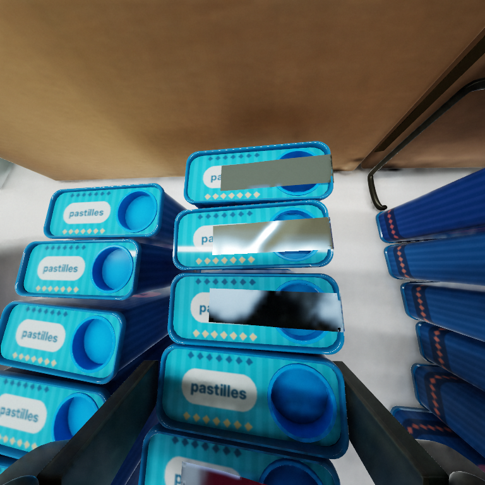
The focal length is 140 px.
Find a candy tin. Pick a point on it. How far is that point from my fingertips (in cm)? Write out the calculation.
Where the fingertips would meet: pixel (243, 360), depth ≈ 8.3 cm
Candy tin: pixel (78, 271), depth ≈ 8.4 cm
Forward = object depth - fingertip depth = 8.4 - 8.3 = 0.1 cm
Right of the fingertips ≈ -9.9 cm
Down from the fingertips ≈ -5.2 cm
Distance = √(forward² + right² + down²) = √(0.1² + (-9.9)² + (-5.2)²) = 11.2 cm
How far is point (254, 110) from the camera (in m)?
0.10
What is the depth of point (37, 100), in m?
0.10
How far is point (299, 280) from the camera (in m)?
0.07
